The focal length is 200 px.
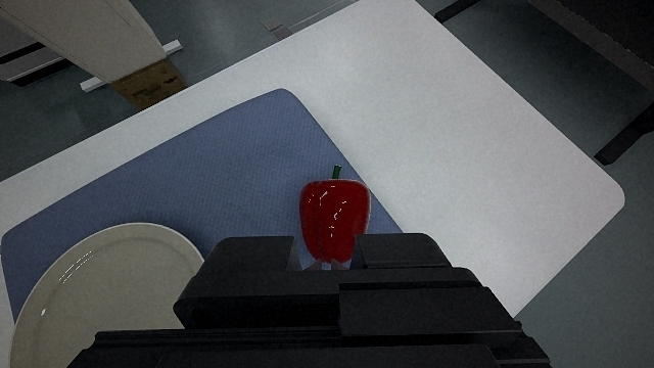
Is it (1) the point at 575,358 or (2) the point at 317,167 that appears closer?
(2) the point at 317,167

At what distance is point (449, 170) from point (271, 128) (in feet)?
0.93

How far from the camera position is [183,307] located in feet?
0.12

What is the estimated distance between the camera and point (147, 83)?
1034 millimetres

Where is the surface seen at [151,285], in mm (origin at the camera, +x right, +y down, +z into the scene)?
(-192, 112, 217)

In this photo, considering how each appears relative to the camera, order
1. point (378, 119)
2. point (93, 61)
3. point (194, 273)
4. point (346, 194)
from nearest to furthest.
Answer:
point (346, 194) < point (194, 273) < point (378, 119) < point (93, 61)

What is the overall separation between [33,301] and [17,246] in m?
0.09

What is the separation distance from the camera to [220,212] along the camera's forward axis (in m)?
0.25

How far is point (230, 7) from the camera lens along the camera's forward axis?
1419 mm

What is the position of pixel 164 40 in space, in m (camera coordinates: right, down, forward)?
(-1.094, -0.964, 1.330)

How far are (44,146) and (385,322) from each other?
1.94m

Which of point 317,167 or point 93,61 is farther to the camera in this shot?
point 93,61

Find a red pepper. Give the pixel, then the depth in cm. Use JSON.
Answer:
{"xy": [333, 236], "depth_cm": 18.1}

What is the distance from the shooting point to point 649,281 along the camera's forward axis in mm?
946

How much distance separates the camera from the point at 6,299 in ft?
0.85

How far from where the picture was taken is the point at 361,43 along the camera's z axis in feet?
1.27

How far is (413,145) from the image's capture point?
1.073 feet

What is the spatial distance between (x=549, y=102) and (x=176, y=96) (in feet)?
6.18
